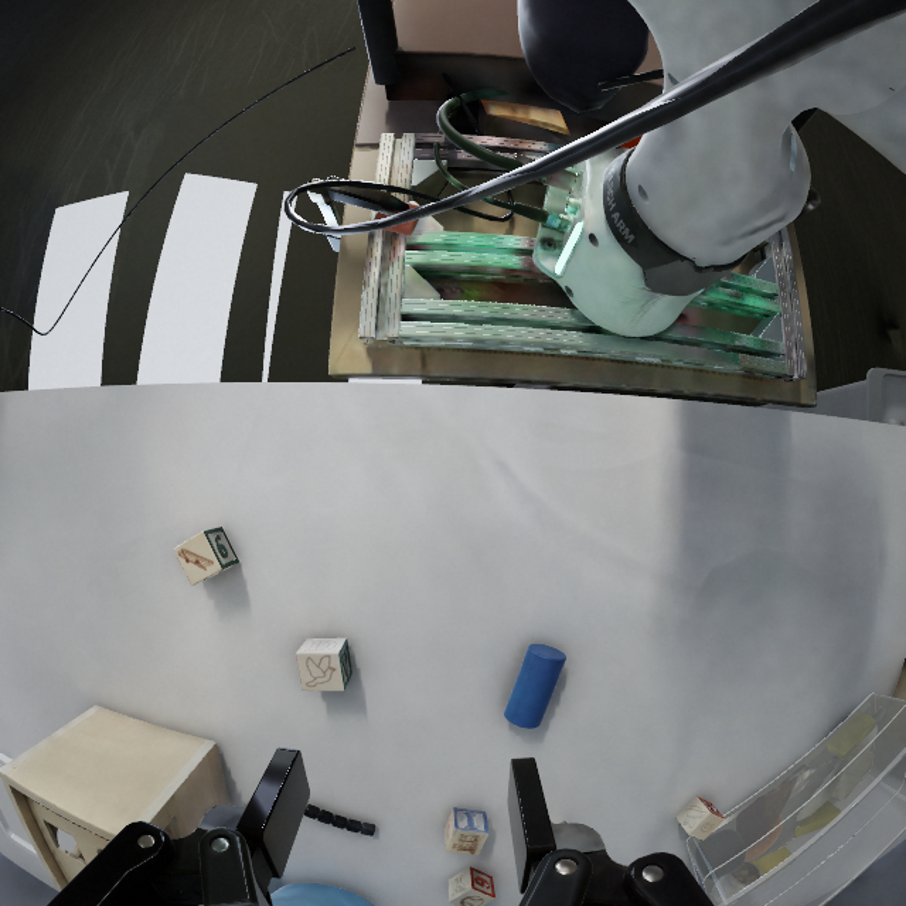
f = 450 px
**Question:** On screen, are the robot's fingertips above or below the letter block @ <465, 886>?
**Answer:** The robot's fingertips appear above the letter block @ <465, 886> in the frame.

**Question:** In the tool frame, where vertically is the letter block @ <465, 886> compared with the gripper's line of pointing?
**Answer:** 11.7 inches down in the tool frame.

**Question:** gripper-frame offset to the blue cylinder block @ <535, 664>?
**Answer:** In the gripper frame, the offset from the fingertips to the blue cylinder block @ <535, 664> is 2.8 inches to the right, 2.2 inches down and 6.3 inches forward.

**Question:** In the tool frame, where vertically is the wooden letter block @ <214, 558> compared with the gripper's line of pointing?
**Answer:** I'd say 0.6 inches up.

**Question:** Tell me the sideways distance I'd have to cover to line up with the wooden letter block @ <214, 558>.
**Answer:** 5.8 inches to the left, more or less.

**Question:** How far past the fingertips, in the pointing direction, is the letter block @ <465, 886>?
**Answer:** Close to 5.3 inches.

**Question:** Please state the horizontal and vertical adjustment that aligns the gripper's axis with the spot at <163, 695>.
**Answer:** The in-plane displacement from the gripper axis to the spot at <163, 695> amounts to 9.2 inches to the left and 4.8 inches down.

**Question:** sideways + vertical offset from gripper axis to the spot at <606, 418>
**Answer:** You'd go 4.9 inches to the right and 4.3 inches up.

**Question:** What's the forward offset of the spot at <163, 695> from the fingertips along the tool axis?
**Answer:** 6.7 inches from the fingertips.

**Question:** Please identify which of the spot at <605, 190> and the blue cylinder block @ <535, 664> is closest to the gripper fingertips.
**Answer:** the blue cylinder block @ <535, 664>

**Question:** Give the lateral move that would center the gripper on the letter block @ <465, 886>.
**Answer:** My estimate is 1.0 inches to the right.

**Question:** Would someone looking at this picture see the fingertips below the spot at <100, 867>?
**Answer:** No.

